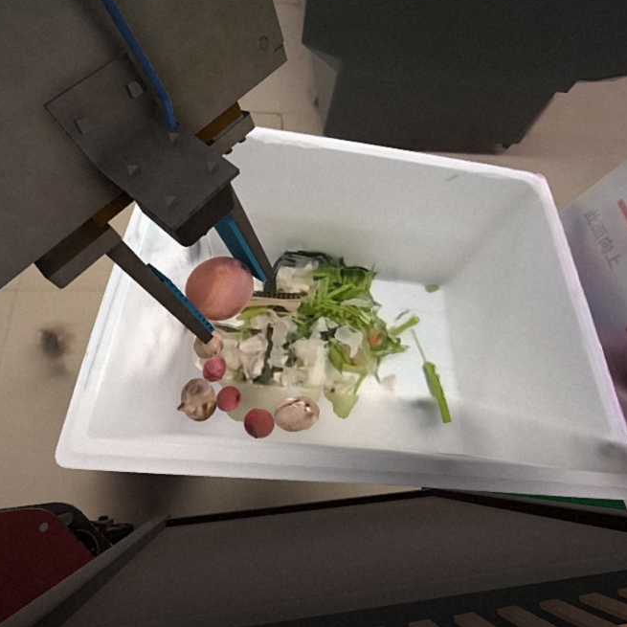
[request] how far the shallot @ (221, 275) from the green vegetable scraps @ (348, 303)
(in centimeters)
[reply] 51.7
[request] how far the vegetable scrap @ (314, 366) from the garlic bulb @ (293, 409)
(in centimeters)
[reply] 9.0
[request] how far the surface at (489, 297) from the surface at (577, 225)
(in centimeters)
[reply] 17.3
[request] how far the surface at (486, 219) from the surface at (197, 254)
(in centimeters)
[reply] 51.1
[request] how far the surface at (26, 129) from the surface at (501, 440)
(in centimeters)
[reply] 68.4
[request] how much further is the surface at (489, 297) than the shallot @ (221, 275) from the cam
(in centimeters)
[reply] 48.2
